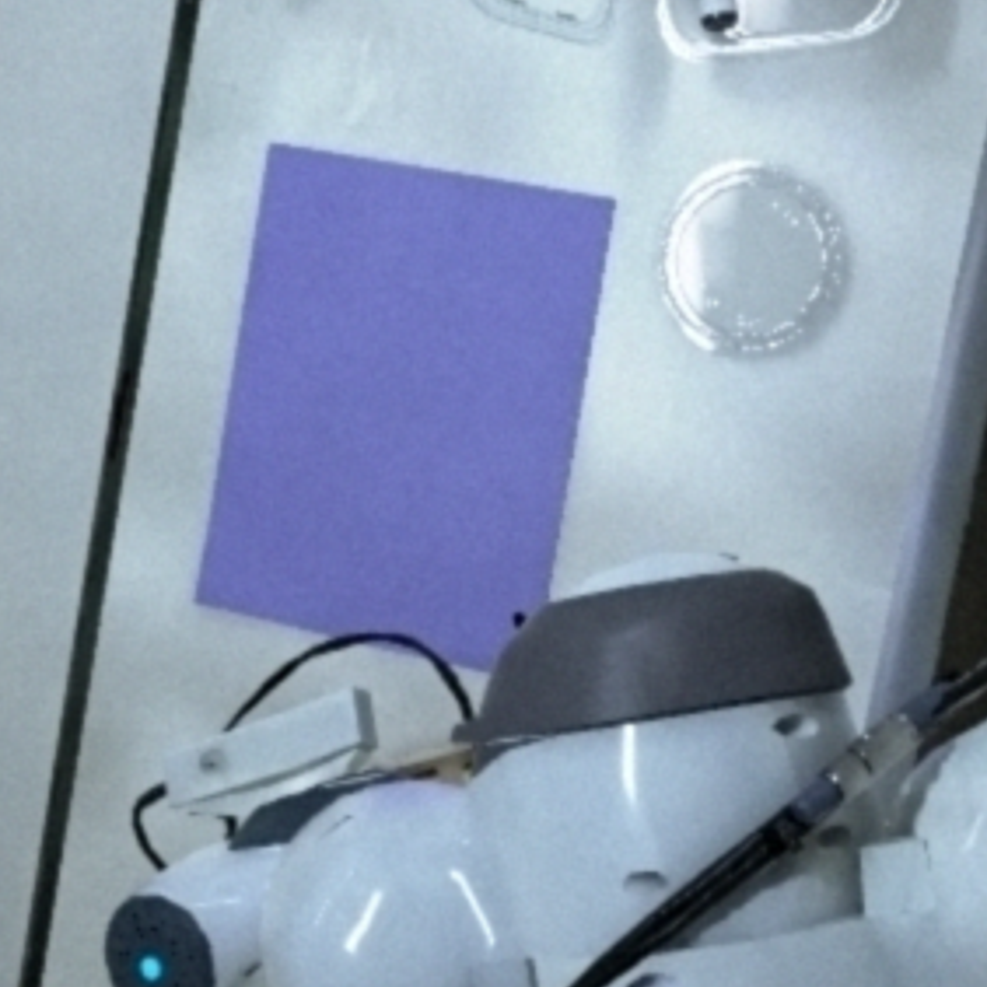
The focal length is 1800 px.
Jaw opening for the clear lid at pixel (729, 267)?
1) 0.12m 2) 0.06m
1
How far is the purple paper at pixel (337, 425) from me, looking through this camera?
1) 1.25m 2) 2.53m
1
If you measured straight from the purple paper at pixel (337, 425) to the clear lid at pixel (729, 267) with a ruler, what would you get?
1) 0.29m 2) 0.54m
1
How far is the clear lid at pixel (729, 267) from where the picture was taken?
1) 1.15m 2) 2.37m
1
